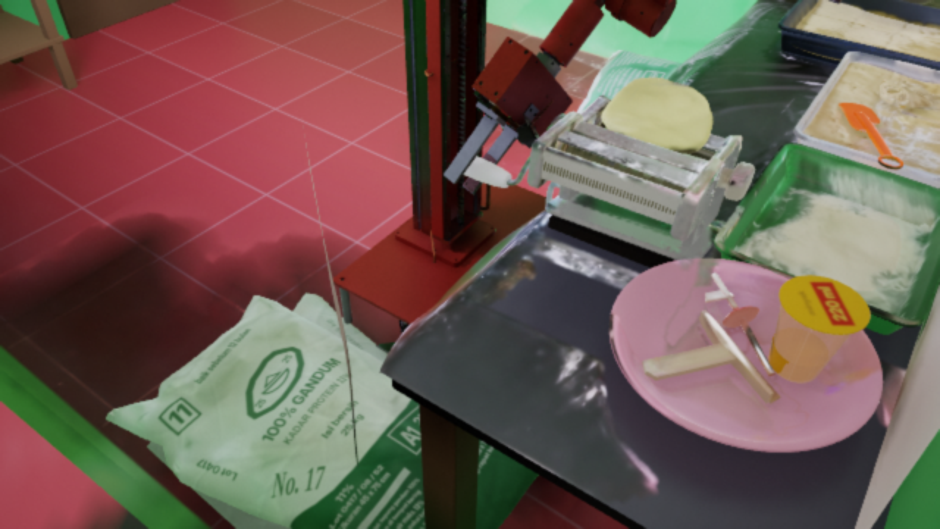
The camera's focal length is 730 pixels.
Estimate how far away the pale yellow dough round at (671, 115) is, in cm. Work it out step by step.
True size: about 11.2 cm
Opposite edges: (615, 97), (712, 128)
Size in pixels = sqrt((712 - 615)^2 + (128 - 97)^2) = 102 px
Depth = focal length * true size / size in pixels = 730 * 11.2 / 102 = 80.2 cm
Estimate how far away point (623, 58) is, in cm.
270.3
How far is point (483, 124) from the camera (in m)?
0.913
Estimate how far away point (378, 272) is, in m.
1.653
